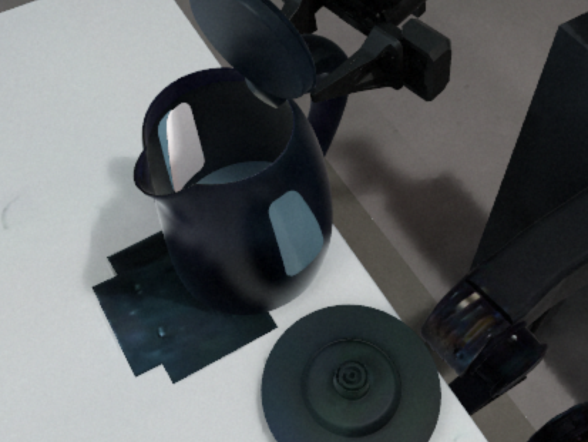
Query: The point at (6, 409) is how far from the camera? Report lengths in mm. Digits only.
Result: 613
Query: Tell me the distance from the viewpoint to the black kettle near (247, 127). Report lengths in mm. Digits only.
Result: 656
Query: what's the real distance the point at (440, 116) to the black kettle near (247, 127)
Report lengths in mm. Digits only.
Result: 1191
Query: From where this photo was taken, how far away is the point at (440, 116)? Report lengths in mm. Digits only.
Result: 1756
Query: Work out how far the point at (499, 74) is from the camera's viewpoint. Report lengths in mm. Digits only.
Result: 1828
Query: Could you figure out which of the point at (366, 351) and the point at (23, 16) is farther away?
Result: point at (23, 16)
